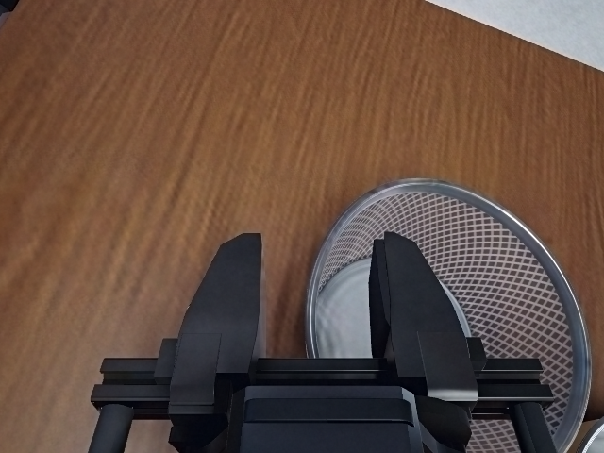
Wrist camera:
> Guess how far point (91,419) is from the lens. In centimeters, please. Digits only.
17.4
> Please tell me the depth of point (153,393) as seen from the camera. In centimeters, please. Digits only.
10.4
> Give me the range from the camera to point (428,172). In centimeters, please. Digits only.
25.7
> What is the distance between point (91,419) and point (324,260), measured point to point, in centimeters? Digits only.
10.5
